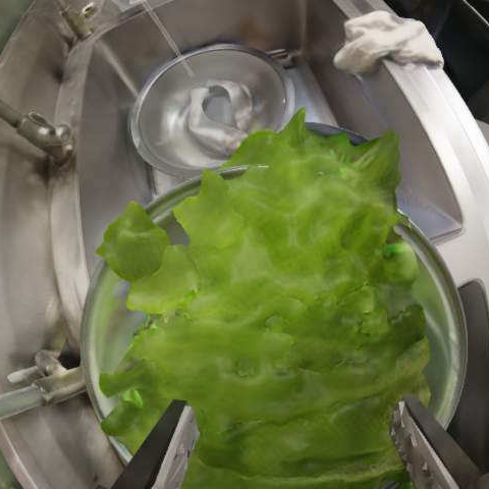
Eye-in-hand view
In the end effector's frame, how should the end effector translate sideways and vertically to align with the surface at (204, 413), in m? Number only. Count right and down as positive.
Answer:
-0.053, 0.058
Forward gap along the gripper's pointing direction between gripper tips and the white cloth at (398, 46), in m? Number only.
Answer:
0.201
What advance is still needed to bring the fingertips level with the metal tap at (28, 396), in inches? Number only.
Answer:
1.5
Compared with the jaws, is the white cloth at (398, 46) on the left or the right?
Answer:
right
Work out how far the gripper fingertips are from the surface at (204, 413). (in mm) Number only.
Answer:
102
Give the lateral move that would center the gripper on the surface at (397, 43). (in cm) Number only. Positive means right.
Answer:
14.2
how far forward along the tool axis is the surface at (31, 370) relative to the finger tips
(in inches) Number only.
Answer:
3.0
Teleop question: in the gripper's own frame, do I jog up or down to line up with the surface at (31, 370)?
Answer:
down
